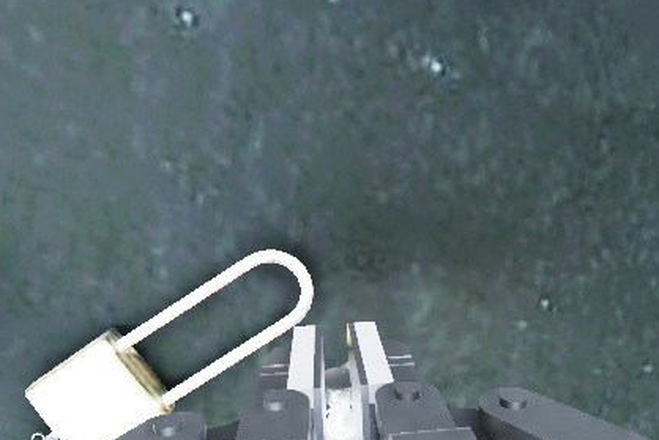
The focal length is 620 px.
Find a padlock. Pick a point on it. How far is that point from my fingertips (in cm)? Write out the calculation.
Where the fingertips would meet: at (337, 372), depth ≈ 15.1 cm
Padlock: at (106, 368), depth ≈ 21.6 cm
Ahead = object depth - fingertip depth = 21.6 - 15.1 = 6.5 cm
Right of the fingertips ≈ -8.2 cm
Down from the fingertips ≈ 1.4 cm
Distance = √(ahead² + right² + down²) = √(6.5² + (-8.2)² + 1.4²) = 10.6 cm
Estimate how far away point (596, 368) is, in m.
0.24
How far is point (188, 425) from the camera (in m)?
0.11
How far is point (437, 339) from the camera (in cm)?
23.2
